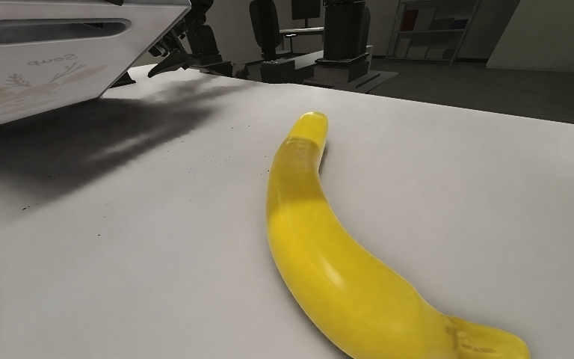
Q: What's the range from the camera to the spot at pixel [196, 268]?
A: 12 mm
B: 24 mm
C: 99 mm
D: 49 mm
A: C: 99 mm
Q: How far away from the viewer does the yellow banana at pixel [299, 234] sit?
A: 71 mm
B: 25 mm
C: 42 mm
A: A: 71 mm
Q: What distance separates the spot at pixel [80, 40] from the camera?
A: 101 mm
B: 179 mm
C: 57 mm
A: B: 179 mm
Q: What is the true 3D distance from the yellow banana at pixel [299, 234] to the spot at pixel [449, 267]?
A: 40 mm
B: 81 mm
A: B: 81 mm
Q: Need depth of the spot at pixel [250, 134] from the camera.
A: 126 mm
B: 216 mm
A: B: 216 mm
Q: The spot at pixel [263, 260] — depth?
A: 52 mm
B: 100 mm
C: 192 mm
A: B: 100 mm
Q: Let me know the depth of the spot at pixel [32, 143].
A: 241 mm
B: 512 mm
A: A: 241 mm
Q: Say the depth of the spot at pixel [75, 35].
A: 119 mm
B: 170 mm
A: B: 170 mm
